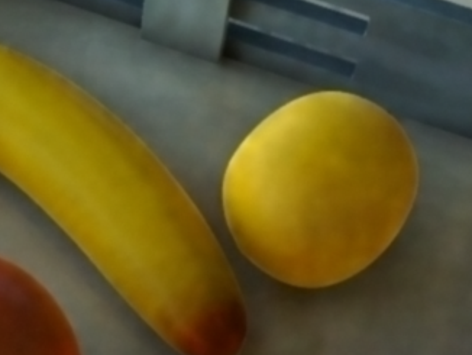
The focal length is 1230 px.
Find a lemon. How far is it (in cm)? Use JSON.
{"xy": [361, 193], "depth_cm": 35.1}
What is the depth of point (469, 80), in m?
0.414
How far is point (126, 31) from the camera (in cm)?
45.3
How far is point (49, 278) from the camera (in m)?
0.372
